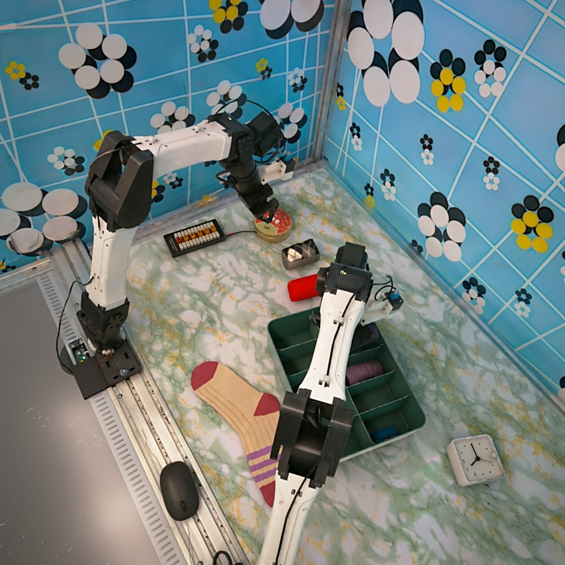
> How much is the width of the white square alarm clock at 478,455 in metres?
0.089
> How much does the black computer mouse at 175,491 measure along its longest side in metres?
0.101
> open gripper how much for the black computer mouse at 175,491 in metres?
0.062
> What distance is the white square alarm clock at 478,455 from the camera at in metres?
0.890
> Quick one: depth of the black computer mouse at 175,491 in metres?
0.821
